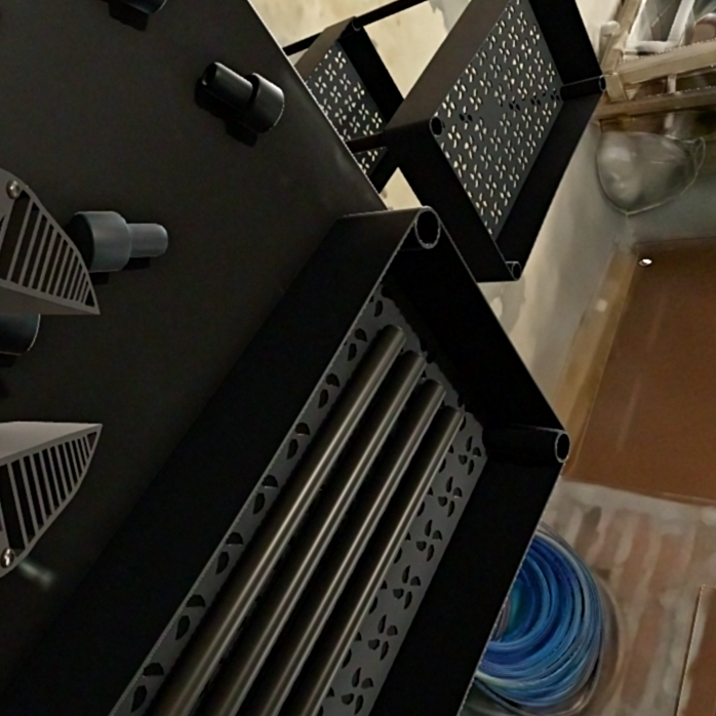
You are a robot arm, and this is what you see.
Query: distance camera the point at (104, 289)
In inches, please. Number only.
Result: 9.8
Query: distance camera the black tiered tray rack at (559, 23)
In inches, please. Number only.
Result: 30.1
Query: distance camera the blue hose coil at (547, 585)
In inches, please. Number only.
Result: 66.1
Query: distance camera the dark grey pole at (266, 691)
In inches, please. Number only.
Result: 11.8
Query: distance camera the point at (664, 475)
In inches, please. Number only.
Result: 73.7
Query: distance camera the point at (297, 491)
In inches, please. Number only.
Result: 12.0
